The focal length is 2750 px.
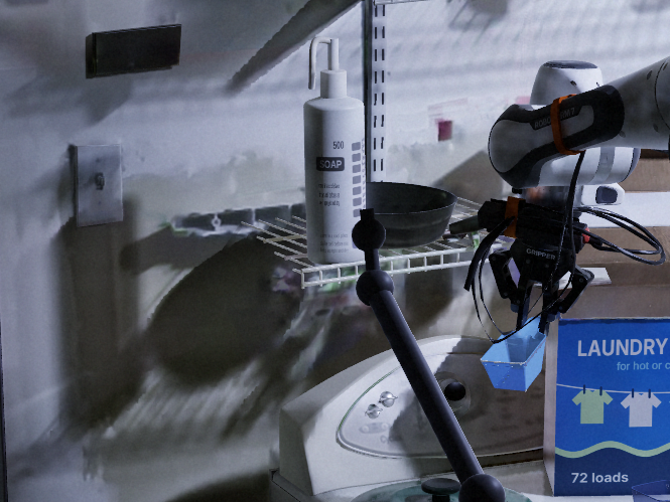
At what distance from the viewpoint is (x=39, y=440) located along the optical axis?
12.561 ft

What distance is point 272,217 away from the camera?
392.6cm

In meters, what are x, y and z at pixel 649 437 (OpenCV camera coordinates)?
(0.410, 0.243, 3.589)

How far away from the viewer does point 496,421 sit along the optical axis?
12.326 ft

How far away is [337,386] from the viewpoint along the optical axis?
3.713 metres

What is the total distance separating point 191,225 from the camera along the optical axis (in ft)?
12.700

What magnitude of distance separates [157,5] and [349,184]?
1.335 ft

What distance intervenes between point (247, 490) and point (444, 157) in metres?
0.565

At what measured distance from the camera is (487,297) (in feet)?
13.495

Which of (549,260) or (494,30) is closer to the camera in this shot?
(549,260)

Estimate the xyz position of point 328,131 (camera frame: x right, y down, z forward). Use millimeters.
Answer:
(-8, -156, 3579)

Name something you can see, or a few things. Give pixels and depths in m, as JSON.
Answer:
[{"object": "white pump bottle", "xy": [337, 201], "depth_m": 3.599}]

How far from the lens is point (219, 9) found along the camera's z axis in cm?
382.6

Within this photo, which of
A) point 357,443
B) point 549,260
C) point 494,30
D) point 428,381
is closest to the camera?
point 428,381

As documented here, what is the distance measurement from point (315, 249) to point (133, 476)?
1.637 ft

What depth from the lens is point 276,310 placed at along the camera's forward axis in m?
3.957

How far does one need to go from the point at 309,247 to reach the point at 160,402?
0.406 m
